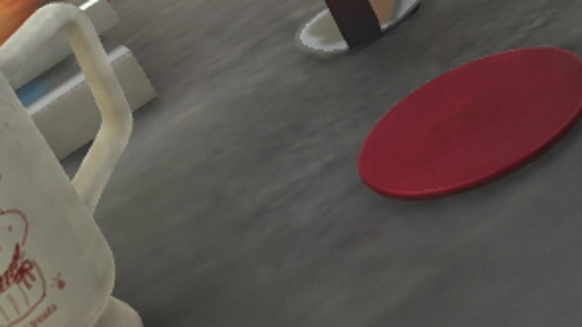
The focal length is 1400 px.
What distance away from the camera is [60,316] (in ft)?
1.396

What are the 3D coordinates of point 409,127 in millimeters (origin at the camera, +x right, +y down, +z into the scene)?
(42, -13, 503)

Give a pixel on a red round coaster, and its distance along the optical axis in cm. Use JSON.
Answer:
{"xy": [448, 127], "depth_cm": 49.0}

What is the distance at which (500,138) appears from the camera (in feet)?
1.530

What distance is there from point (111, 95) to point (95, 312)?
7.6 centimetres

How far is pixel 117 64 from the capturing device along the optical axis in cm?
63.6

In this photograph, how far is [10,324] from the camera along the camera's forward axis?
41.6cm

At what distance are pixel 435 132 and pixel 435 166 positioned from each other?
0.023 meters

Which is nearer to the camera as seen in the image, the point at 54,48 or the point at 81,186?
the point at 81,186

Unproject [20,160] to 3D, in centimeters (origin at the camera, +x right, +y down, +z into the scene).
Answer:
(-8.1, -0.1, 41.9)

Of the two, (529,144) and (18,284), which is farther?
(529,144)

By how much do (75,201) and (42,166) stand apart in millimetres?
20

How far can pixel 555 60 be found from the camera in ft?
1.625

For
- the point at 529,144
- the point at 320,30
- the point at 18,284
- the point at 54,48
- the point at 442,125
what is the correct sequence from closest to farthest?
the point at 18,284 → the point at 529,144 → the point at 442,125 → the point at 320,30 → the point at 54,48

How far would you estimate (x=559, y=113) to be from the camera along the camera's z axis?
46.3 centimetres

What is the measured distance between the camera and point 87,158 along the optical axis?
476 millimetres

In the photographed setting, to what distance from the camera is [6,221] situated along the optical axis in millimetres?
412

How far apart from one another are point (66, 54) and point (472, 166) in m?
0.271
